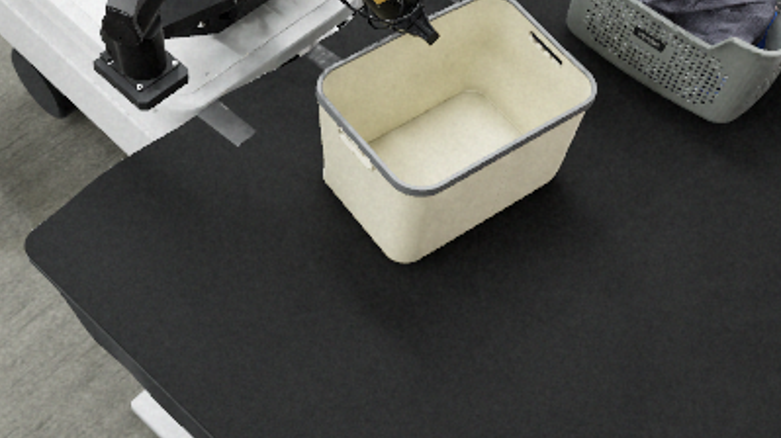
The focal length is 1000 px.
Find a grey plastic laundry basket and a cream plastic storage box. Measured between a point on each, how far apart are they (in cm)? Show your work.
Grey plastic laundry basket: at (735, 98), depth ≈ 156.2 cm
Cream plastic storage box: at (386, 108), depth ≈ 150.4 cm
Gap in the image plane ≈ 54.8 cm
Depth gap = 156.2 - 150.4 = 5.8 cm
Total distance = √(gap in the image plane² + depth gap²) = √(54.8² + 5.8²) = 55.1 cm
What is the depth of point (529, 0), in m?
1.754
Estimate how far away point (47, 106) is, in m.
2.389
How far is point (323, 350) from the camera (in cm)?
135.3
